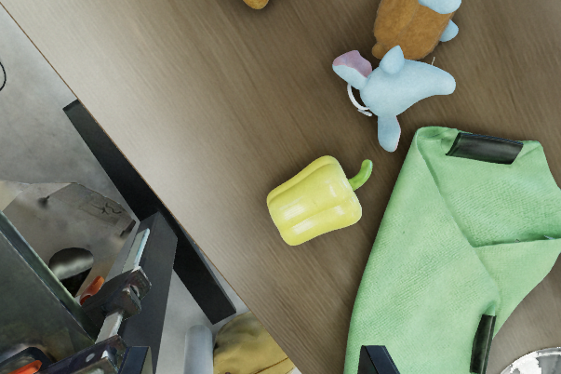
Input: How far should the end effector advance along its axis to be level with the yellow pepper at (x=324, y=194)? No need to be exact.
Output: About 14 centimetres.
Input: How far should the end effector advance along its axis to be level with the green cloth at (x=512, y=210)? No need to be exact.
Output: About 19 centimetres.
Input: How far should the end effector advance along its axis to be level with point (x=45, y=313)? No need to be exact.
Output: About 18 centimetres.
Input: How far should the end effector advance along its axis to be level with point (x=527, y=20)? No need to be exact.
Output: About 19 centimetres.
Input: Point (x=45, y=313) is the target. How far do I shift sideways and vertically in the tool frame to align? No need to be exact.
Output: In the tool frame, pointing the fingers straight at point (x=45, y=313) calls for a shift of 15 centimetres to the left and 8 centimetres down.
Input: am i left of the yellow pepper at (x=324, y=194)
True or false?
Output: true
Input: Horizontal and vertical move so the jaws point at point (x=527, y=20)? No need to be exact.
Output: The move is 18 centimetres to the right and 12 centimetres up.
